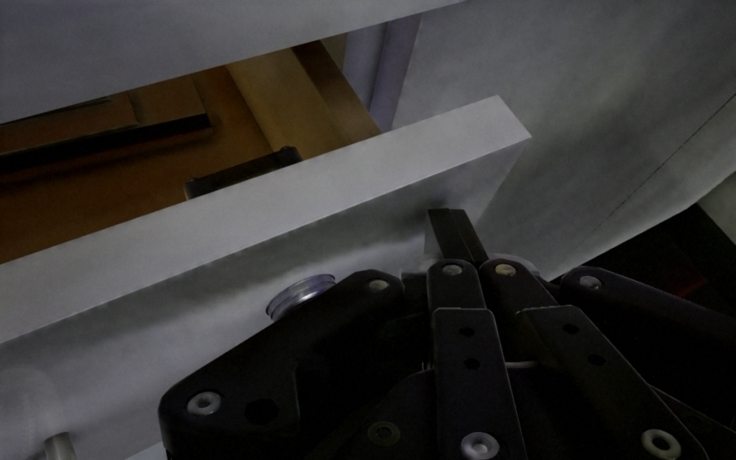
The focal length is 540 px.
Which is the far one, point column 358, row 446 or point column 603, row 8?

Point column 603, row 8.

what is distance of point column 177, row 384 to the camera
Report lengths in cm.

Roughly 9.1 centimeters.

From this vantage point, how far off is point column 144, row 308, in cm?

Roughly 13.1 centimeters.

